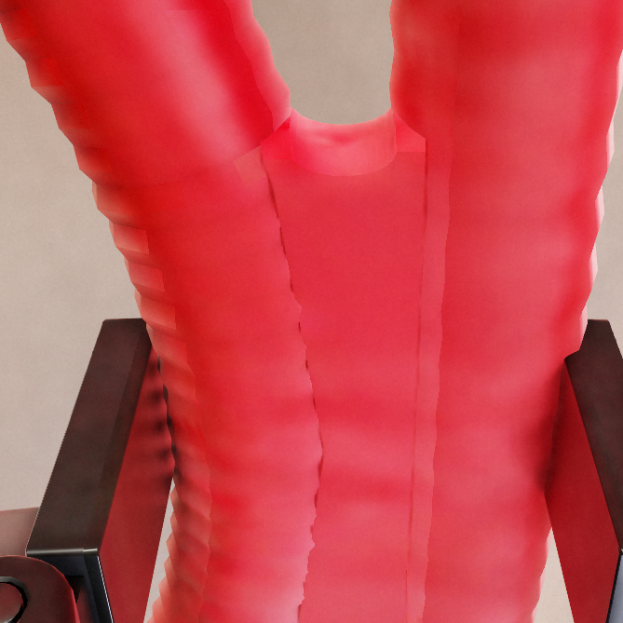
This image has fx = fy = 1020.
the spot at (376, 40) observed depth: 43.1 cm
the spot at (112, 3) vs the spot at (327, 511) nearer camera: the spot at (112, 3)
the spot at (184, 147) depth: 9.8 cm
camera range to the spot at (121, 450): 10.4 cm
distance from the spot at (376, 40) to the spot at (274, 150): 34.6 cm
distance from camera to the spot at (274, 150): 10.0 cm
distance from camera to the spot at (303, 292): 10.9 cm
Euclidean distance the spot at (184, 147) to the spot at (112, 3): 1.5 cm
